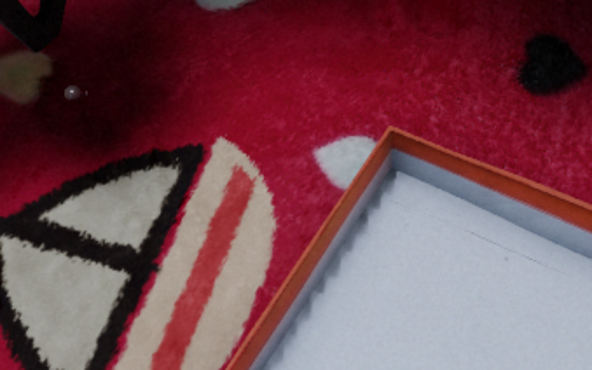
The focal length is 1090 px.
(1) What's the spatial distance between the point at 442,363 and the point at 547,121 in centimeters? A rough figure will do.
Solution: About 14 cm, straight-line.
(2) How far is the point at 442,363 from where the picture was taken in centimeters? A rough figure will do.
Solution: Approximately 43 cm.
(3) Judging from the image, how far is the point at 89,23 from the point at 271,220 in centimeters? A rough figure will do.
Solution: About 14 cm apart.
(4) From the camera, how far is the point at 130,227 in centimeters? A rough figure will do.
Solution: The point at 130,227 sits about 48 cm away.
